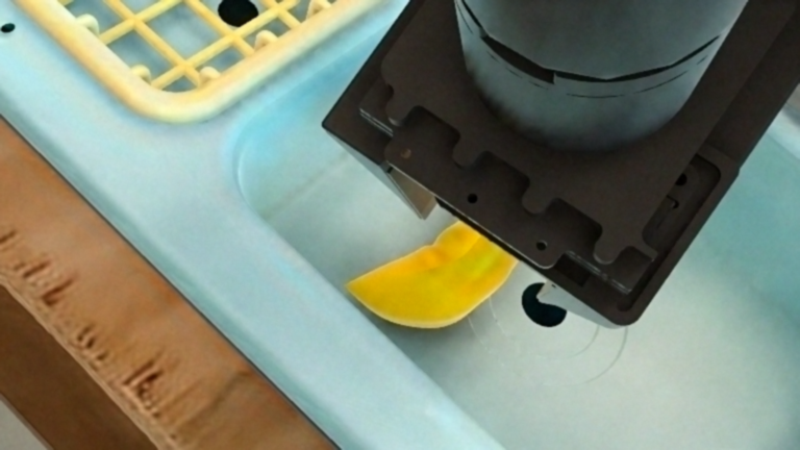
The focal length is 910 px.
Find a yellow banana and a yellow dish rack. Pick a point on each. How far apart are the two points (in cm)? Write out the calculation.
Yellow banana: pixel (425, 273), depth ~ 30.3 cm
Yellow dish rack: pixel (51, 17), depth ~ 27.6 cm
Difference in the image plane ~ 13.9 cm
Depth difference = 30.3 - 27.6 = 2.7 cm
Straight-line distance = sqrt(difference in the image plane**2 + depth difference**2) = sqrt(13.9**2 + 2.7**2) = 14.2 cm
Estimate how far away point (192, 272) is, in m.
0.251
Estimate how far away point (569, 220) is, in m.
0.216
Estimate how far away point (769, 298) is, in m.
0.360
